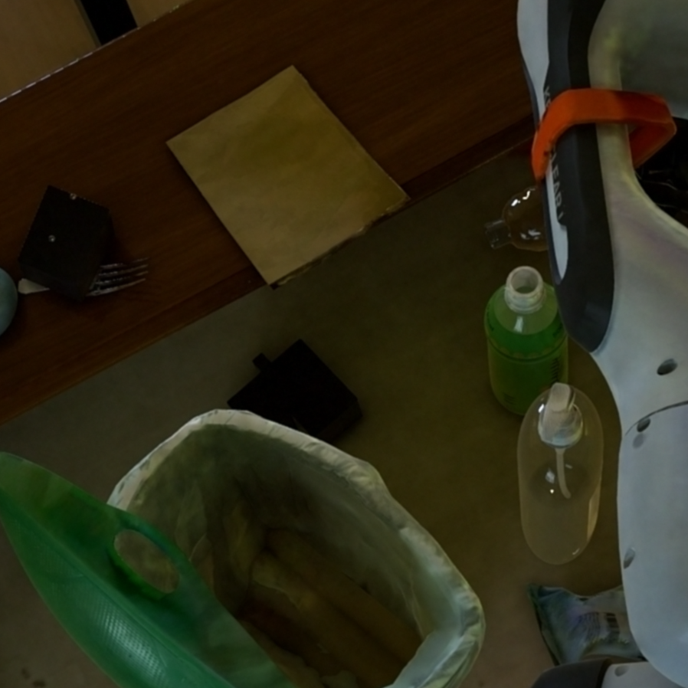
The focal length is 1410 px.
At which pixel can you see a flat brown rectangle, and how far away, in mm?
(258, 181), 1189 mm

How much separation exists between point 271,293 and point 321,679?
368 millimetres

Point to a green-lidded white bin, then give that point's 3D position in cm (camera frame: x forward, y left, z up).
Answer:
(123, 613), at (79.2, 12.4, -15.2)

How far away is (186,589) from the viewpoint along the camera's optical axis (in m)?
0.774

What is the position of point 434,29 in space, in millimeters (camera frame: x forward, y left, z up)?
(1239, -79, 276)

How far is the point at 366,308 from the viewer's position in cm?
131.0

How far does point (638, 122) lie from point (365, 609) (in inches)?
22.84

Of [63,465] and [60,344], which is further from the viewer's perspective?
[63,465]

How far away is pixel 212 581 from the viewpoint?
1.155 meters

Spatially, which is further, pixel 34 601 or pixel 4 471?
pixel 34 601

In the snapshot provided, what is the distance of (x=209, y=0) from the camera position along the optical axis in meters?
1.281

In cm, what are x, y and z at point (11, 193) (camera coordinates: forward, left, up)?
(122.0, 28.8, 13.0)

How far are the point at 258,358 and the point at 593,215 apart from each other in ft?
2.040

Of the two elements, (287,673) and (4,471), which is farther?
(287,673)

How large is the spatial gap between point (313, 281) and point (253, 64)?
8.34 inches

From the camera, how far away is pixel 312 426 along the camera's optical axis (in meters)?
1.225

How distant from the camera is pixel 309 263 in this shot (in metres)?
1.155

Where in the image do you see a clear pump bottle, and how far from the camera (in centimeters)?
(562, 474), 101.8 centimeters

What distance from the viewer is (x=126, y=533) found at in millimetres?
1022

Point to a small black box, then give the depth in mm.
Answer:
[84,234], 1143 mm

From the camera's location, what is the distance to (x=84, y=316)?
45.71 inches
